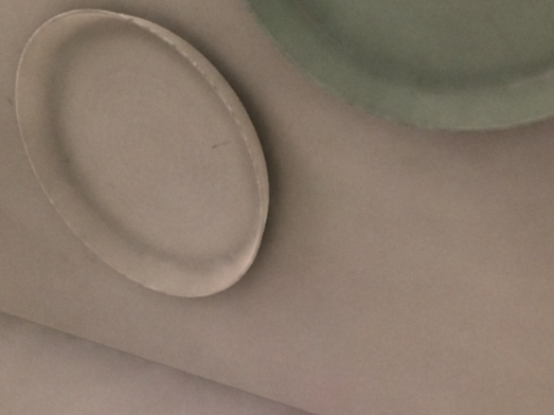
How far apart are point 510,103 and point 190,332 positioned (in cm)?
31.1

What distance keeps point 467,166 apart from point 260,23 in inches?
4.55

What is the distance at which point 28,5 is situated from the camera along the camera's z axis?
15.95 inches

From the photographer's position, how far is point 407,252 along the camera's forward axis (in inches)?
13.70

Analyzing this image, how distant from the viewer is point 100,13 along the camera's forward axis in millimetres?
346

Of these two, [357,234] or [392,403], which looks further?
[392,403]

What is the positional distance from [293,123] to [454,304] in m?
0.13

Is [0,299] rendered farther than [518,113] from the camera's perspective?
Yes

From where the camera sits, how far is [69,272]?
0.53 meters

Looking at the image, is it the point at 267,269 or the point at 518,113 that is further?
the point at 267,269

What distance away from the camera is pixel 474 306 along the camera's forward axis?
343 mm

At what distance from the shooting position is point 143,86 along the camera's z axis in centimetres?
38.2

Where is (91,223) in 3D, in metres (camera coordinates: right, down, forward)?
(-0.128, 0.011, 0.461)

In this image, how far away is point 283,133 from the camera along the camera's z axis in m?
0.35

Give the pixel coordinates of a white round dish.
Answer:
(173, 162)

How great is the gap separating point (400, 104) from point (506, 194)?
7.6 cm

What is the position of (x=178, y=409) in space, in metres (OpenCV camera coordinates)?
(-0.071, 0.145, 0.482)

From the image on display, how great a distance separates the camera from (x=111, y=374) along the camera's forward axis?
527mm
